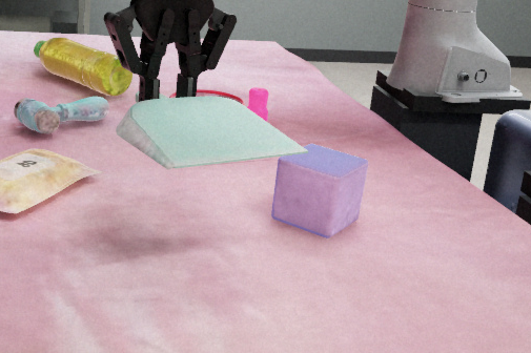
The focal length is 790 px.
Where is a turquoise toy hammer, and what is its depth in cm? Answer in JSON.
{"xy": [80, 110], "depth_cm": 104.0}
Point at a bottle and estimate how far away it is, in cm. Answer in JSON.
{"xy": [63, 55], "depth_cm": 123.3}
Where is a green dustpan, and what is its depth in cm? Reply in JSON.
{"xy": [160, 139], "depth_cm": 66.8}
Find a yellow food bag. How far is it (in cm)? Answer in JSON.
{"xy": [36, 167], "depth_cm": 82.9}
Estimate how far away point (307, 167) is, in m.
0.768
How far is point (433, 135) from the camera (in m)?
1.301
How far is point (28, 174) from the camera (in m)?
0.809
